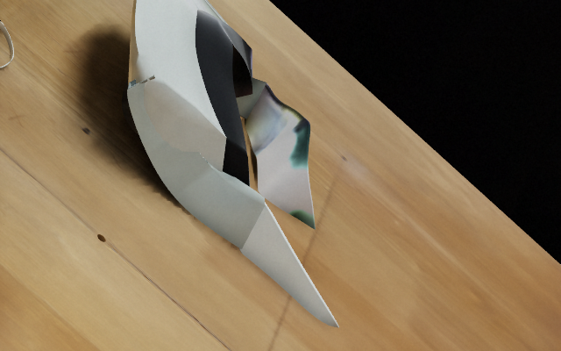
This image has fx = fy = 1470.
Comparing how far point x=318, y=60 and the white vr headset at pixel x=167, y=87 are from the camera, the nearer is the white vr headset at pixel x=167, y=87.
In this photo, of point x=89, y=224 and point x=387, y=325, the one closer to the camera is point x=89, y=224.
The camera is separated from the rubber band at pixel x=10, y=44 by seven hundred ninety-four millimetres.
